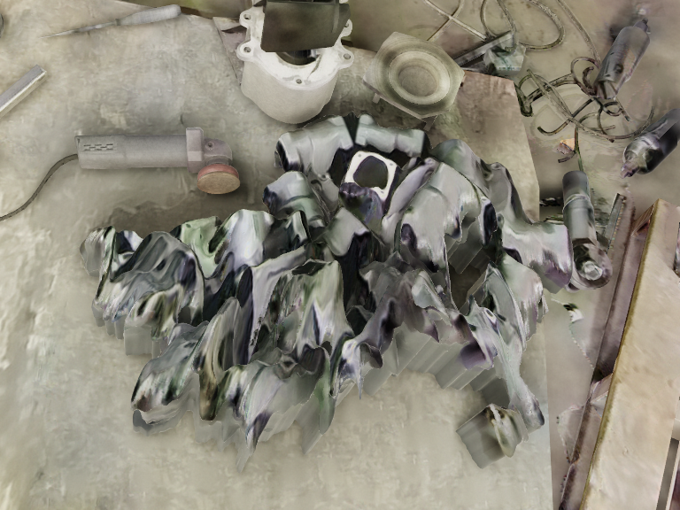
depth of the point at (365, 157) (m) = 1.63
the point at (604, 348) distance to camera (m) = 1.87
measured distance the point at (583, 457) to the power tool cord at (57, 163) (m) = 1.09
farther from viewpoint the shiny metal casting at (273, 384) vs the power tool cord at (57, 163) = power tool cord
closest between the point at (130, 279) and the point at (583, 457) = point at (130, 279)
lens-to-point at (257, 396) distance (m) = 1.35
